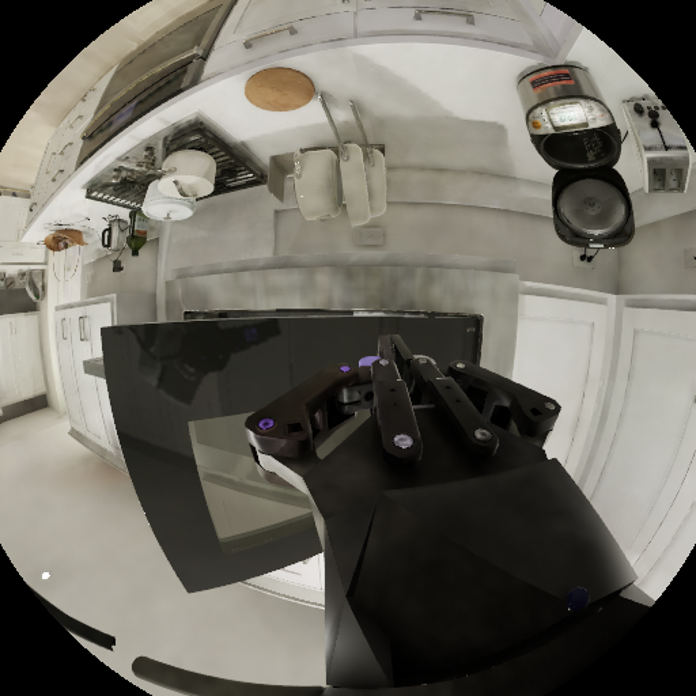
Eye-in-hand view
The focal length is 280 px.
[request] Assess if the spot at (344,392) is at a larger distance from the camera than the cream pan at (352,176). Yes or no?
[reply] No
[request] Tell me the distance from the viewpoint to the green bottle at (139,239).
[reply] ~1.115 m
[request] Any idea how far the cream pan at (352,176) is from the spot at (235,87)?
[reply] ~0.430 m
[request] How big is the depth gap between the spot at (630,288) and the rice cooker at (605,203)?
[reply] ~0.332 m
[request] Compare the spot at (329,46) with the spot at (446,447): which one is closer to the camera?
[reply] The spot at (446,447)
[request] camera to the spot at (235,87) distance pls
[reply] ~0.434 m
[request] How far into the scene is the spot at (447,260), counting from the camera?
[reply] ~0.452 m
